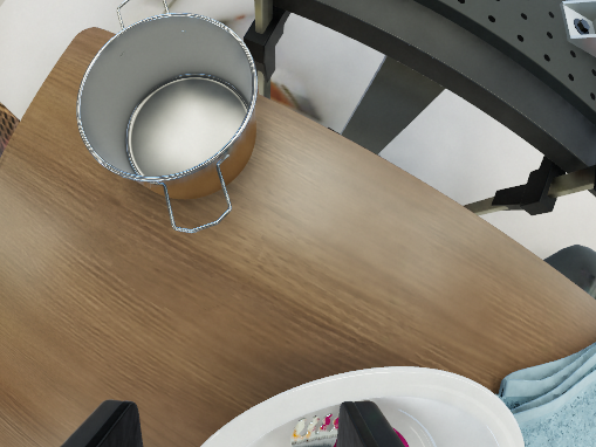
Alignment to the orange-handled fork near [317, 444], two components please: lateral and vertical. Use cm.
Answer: Right by 3.4 cm, then down by 7.1 cm.
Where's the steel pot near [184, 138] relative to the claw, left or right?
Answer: Left.
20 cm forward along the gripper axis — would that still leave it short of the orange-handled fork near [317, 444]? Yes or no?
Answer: No.
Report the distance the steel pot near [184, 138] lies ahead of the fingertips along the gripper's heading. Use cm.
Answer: Roughly 16.5 cm.
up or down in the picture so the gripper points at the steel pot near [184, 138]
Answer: Up.
